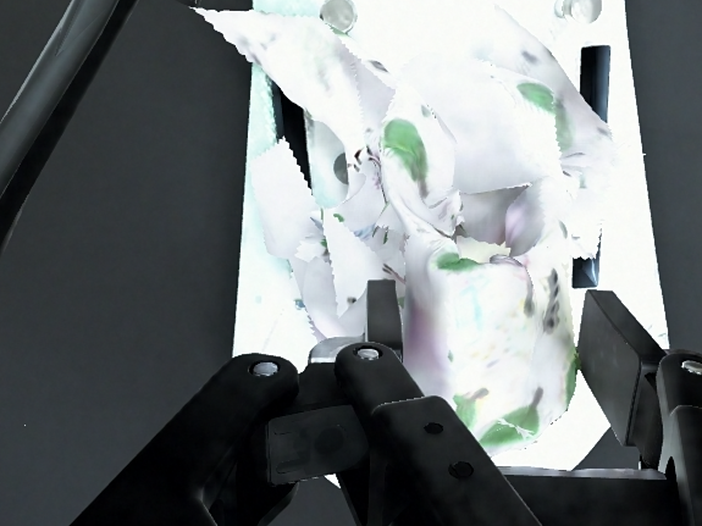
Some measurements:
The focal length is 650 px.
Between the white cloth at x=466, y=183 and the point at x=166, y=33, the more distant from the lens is the point at x=166, y=33.
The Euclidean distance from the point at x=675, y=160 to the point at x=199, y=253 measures 20.3 cm.
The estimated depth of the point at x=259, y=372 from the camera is 11.5 cm.
